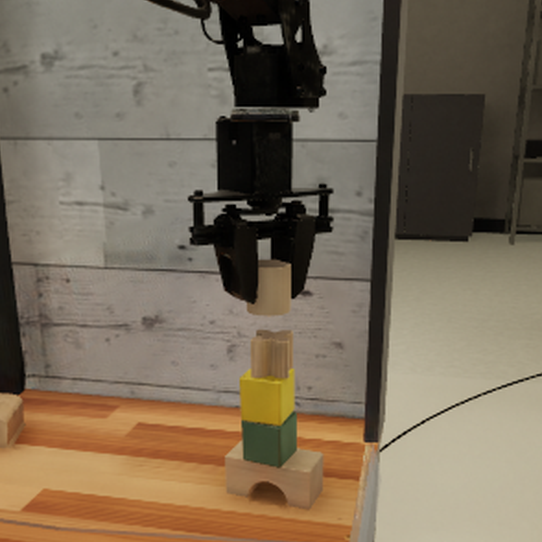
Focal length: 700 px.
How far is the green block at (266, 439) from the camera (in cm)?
47.1
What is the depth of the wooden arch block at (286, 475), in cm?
47.4
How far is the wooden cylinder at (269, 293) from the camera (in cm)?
42.2
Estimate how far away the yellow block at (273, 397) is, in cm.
47.1
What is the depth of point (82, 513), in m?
0.459
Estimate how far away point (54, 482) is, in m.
0.498
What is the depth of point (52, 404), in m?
0.631
